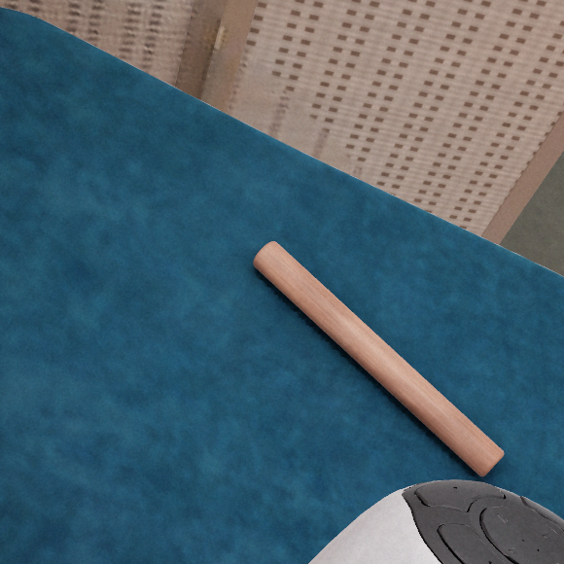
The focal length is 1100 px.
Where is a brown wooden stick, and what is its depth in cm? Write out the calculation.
Location: (318, 295)
Endpoints: (259, 250), (494, 465)
Apparent size = sqrt((494 - 259)^2 + (465 - 250)^2) = 319 px
Physical size ≈ 23.4 cm
Depth = focal length * physical size / apparent size = 1100 * 23.4 / 319 = 80.7 cm
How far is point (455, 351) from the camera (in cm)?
86.2
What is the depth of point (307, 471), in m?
0.761
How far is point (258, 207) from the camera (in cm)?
87.1
